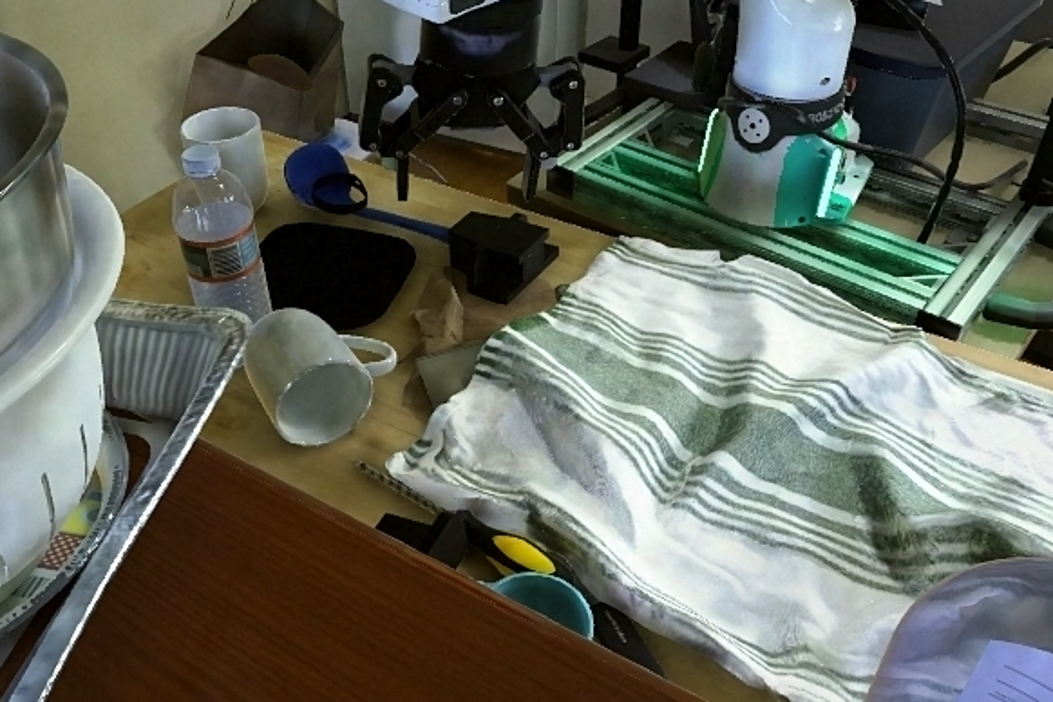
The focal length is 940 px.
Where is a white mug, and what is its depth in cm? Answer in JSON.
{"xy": [283, 373], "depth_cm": 70.7}
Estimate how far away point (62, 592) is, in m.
0.457
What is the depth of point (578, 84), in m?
0.606
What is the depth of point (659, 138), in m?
1.294
